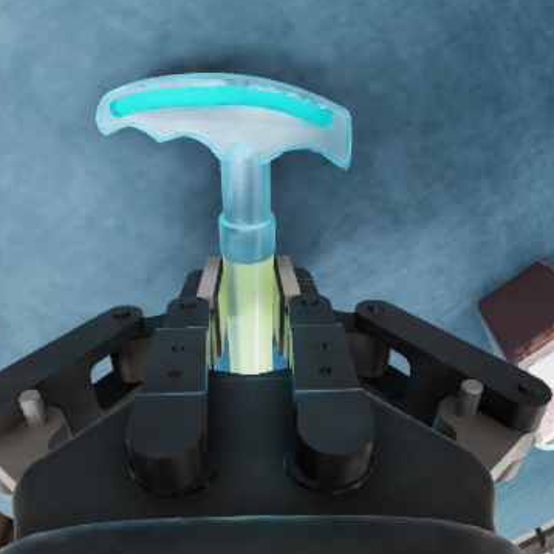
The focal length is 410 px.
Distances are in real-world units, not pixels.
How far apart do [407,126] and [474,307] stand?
0.110m

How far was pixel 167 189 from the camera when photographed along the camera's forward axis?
6.11 inches

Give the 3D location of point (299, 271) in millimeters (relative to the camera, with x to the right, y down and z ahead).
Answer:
(8, -2, 149)

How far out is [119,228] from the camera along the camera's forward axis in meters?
0.164

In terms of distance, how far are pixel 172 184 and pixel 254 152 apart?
5.2cm

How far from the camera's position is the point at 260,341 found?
0.514 feet

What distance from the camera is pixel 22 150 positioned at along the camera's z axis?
139 mm

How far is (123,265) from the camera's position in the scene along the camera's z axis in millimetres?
174

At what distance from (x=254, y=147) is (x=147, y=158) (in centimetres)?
5.4

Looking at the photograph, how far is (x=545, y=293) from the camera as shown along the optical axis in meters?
0.172

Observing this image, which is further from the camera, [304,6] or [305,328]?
[304,6]

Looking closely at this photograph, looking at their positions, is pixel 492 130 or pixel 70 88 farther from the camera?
pixel 492 130

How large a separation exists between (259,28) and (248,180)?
2.21 inches

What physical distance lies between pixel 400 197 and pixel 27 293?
0.602 feet

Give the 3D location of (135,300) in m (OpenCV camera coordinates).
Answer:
(-0.067, 0.012, 0.186)

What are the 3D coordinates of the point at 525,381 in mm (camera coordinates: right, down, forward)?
(53, 23, 75)

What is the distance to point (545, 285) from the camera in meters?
0.174

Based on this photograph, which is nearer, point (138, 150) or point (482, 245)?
point (138, 150)

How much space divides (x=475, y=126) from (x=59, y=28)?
16.7 centimetres

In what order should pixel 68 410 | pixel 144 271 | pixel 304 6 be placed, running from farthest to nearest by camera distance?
pixel 144 271 → pixel 304 6 → pixel 68 410

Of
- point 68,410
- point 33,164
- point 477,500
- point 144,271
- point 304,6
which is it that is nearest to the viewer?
point 477,500

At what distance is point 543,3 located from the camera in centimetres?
11.5

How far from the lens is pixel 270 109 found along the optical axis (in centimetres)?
10.8
